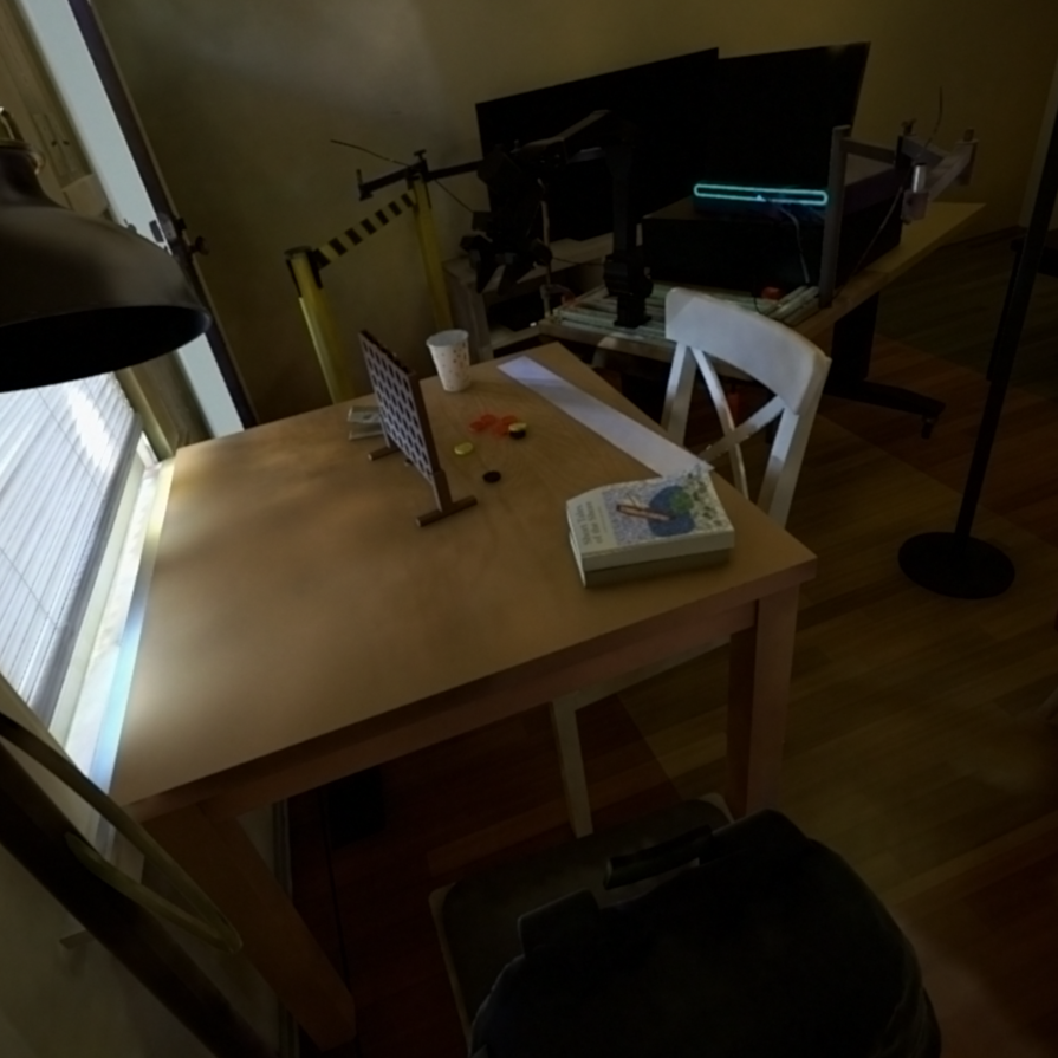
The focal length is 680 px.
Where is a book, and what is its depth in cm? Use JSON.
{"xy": [611, 577], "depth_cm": 89.7}
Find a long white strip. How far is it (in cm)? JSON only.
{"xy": [572, 398], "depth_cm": 136.4}
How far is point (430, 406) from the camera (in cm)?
145.3
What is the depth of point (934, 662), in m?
1.59
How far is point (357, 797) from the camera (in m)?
1.55
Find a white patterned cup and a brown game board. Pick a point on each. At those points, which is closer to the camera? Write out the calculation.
White patterned cup: pixel (452, 346), depth ≈ 142.4 cm
Brown game board: pixel (401, 417), depth ≈ 112.0 cm
Comparison: 112.0 < 142.4
Answer: brown game board
